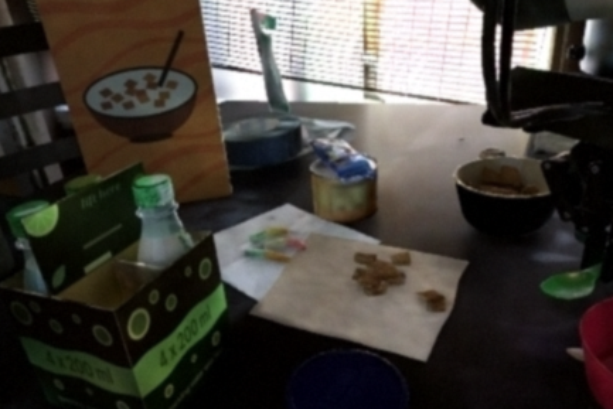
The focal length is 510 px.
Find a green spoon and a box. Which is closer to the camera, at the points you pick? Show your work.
Green spoon: pixel (578, 282), depth ≈ 45.0 cm
Box: pixel (173, 125), depth ≈ 68.9 cm
Comparison: 45.0 < 68.9
Closer to the camera: green spoon
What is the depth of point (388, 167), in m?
0.78
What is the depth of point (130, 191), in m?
0.38
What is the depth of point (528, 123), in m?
0.31
